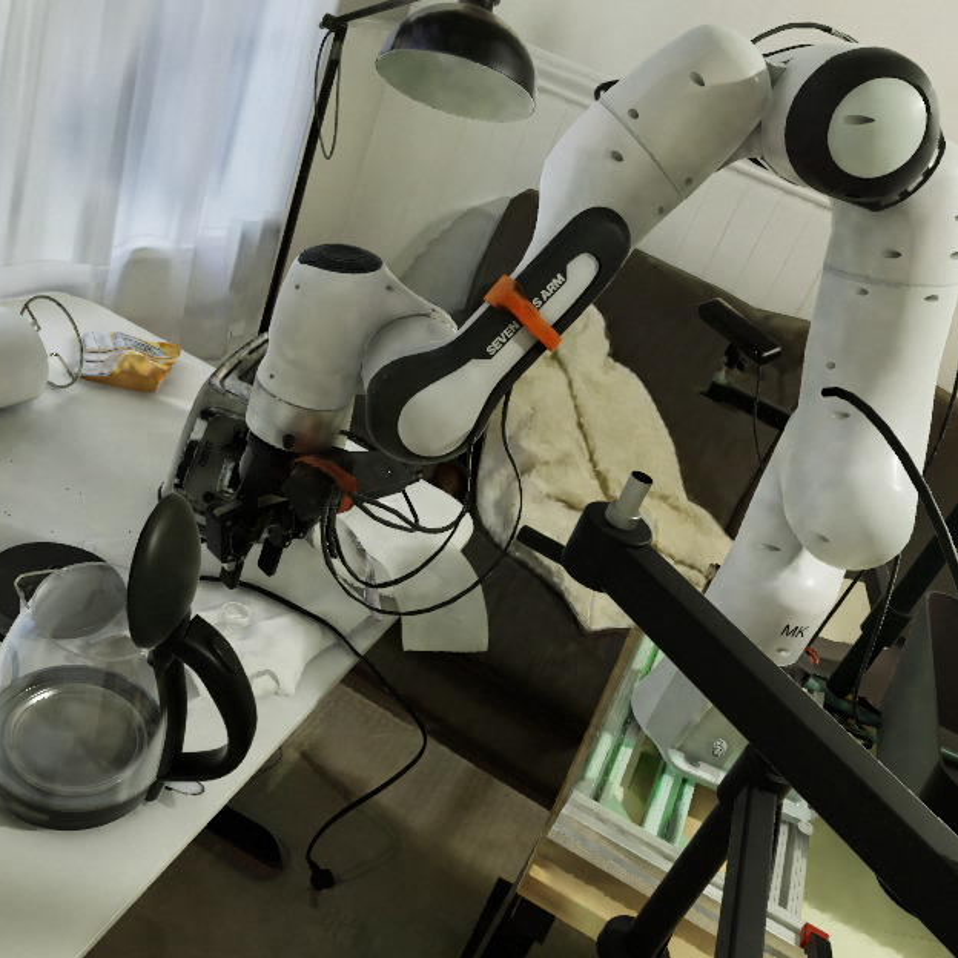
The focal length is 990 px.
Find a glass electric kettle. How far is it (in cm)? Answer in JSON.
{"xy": [85, 714], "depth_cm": 72.4}
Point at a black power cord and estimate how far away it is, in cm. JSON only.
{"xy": [318, 875], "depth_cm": 124.6}
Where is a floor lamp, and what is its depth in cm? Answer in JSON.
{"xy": [462, 66], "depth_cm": 127.3}
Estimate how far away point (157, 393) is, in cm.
141.5
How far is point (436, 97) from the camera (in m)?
1.29
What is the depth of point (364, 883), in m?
1.74
